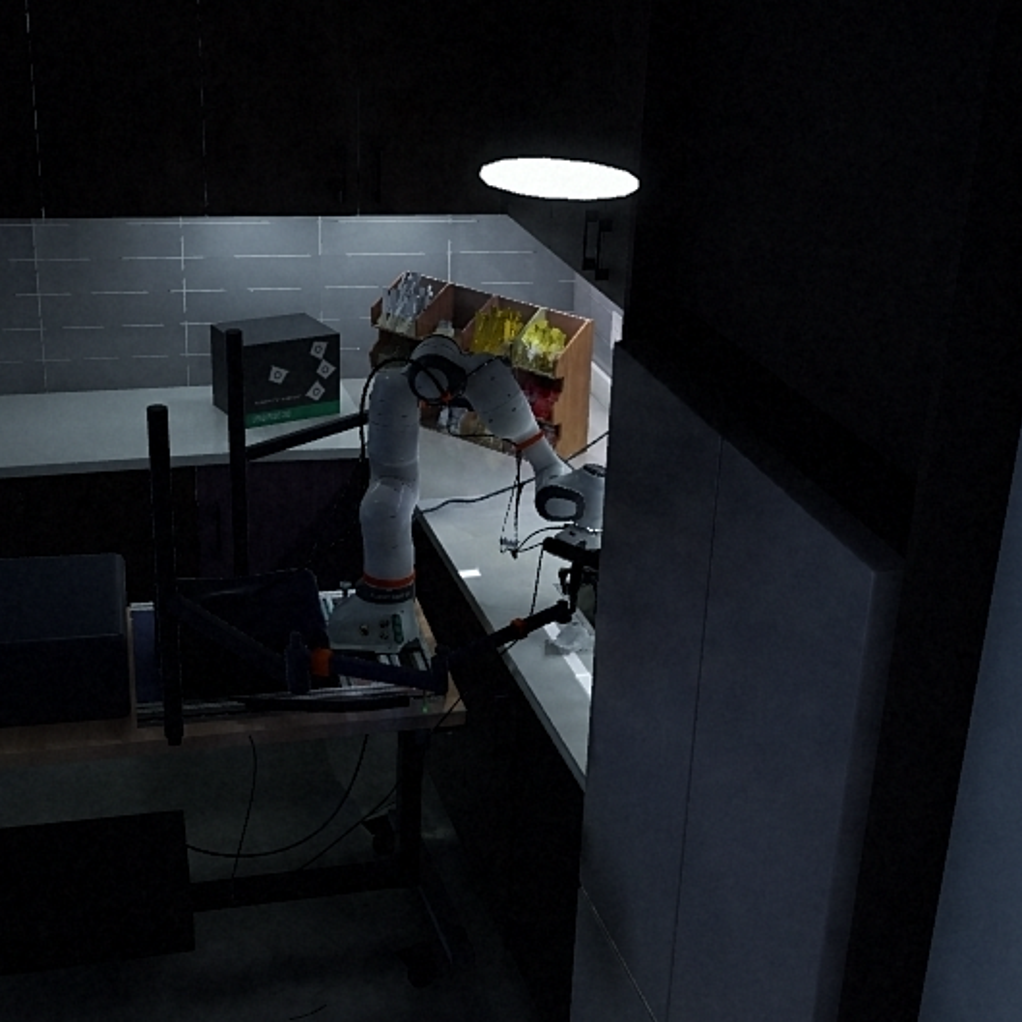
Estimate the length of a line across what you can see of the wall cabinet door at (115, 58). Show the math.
Physical size ≈ 41.8 cm
Edge pixels: (31, 61), (200, 55)
Apparent size = √((200 - 31)² + (61 - 55)²) = 169 px
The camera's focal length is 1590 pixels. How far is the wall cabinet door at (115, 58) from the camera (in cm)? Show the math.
Depth = focal length × physical size / apparent size = 1590 × 41.8 / 169 = 393.3 cm
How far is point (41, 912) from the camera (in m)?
3.493
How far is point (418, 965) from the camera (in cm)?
368.5
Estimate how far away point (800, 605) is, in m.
2.072
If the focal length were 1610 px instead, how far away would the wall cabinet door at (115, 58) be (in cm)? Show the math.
Depth = focal length × physical size / apparent size = 1610 × 41.8 / 169 = 398.2 cm
